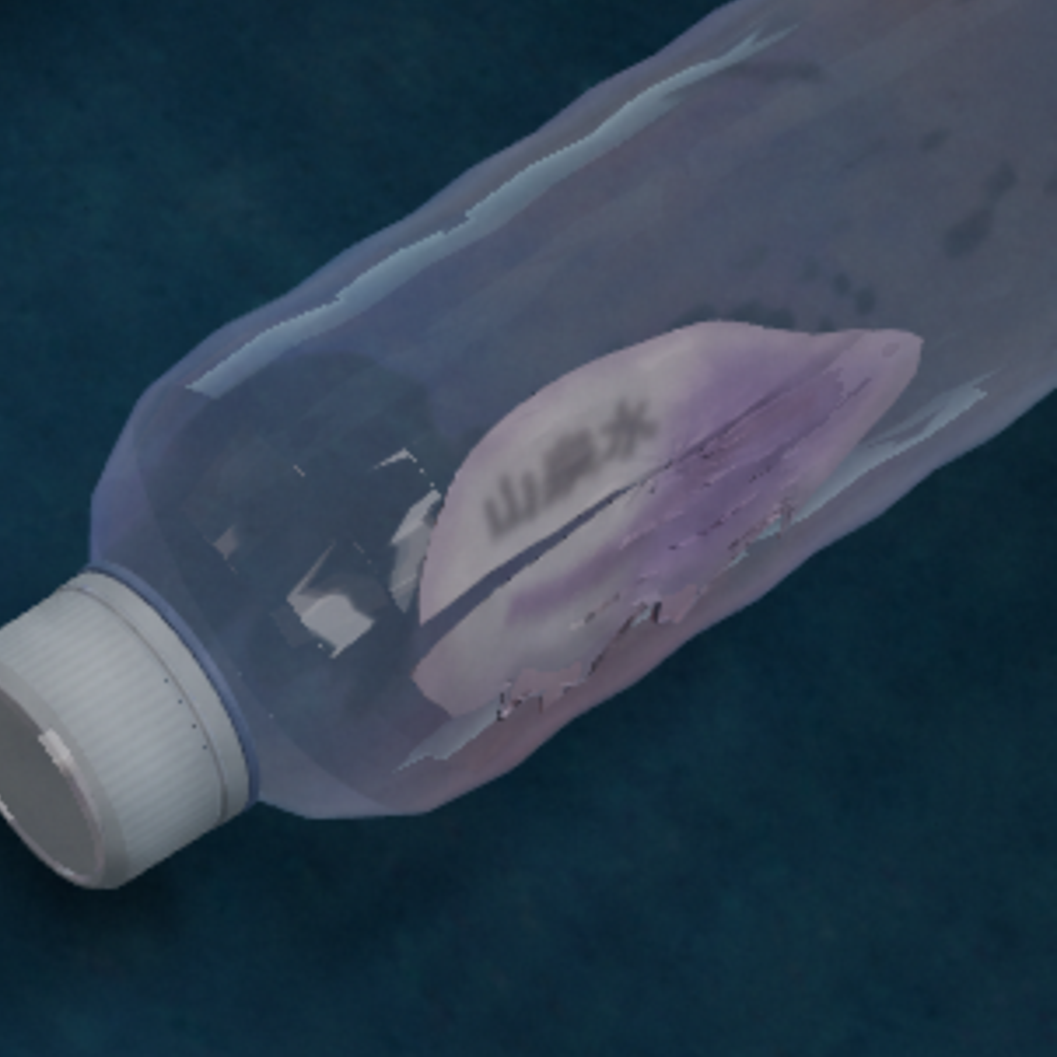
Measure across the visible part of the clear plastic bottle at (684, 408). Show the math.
Real size: about 5.5 cm
Opposite edges: (513, 143), (790, 571)
Size in the image = sqrt((790 - 513)^2 + (571 - 143)^2) = 510 px
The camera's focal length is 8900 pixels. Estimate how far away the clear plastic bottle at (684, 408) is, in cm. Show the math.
Distance = focal length * real size / size in the image = 8900 * 5.5 / 510 = 96.0 cm
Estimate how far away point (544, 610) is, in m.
0.94
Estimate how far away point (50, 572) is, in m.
1.00
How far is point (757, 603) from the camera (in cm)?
99.8
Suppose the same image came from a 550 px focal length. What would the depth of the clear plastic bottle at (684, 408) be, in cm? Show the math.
Distance = focal length * real size / size in the image = 550 * 5.5 / 510 = 5.9 cm
